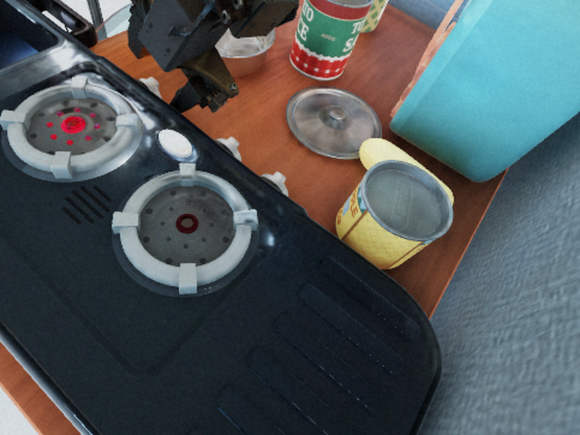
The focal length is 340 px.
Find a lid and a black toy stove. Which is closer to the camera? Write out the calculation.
Lid: at (338, 119), depth ≈ 32.7 cm
Black toy stove: at (244, 332), depth ≈ 18.6 cm
Comparison: 18.6 < 32.7
Answer: black toy stove
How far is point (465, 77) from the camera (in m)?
0.25
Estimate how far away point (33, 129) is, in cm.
23.2
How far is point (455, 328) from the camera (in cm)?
23.4
